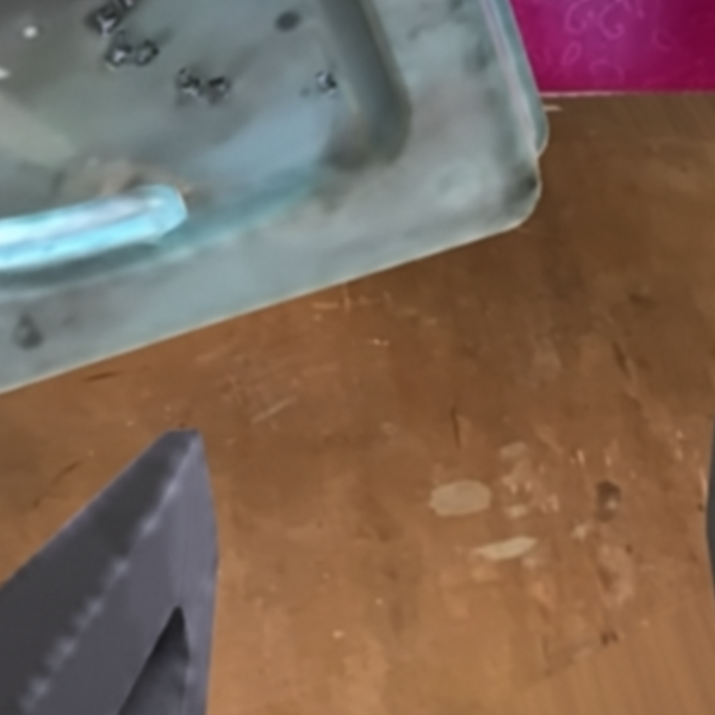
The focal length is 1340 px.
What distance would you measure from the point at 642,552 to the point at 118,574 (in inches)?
17.59

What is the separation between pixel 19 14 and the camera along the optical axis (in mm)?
182

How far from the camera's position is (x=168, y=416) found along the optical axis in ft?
1.952

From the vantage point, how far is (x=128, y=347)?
0.212 m

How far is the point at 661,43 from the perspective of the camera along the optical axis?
0.304 meters

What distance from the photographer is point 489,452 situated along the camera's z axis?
0.564 m

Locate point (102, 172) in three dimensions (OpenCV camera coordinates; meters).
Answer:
(-0.037, -0.027, 0.199)

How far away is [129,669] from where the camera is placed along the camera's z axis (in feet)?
0.307

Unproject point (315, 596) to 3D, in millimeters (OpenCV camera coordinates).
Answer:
(-15, 87, 510)

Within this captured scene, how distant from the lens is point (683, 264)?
2.174 ft

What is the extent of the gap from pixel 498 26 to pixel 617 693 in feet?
1.051

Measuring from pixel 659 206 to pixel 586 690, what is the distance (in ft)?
1.042

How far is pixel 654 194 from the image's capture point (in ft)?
2.347

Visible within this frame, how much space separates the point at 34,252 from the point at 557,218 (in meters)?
0.528

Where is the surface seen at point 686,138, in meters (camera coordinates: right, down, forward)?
(0.192, -0.127, 0.762)

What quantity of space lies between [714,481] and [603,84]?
0.692ft

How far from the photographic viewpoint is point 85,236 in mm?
199

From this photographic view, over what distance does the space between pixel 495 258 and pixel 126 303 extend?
48.2 centimetres
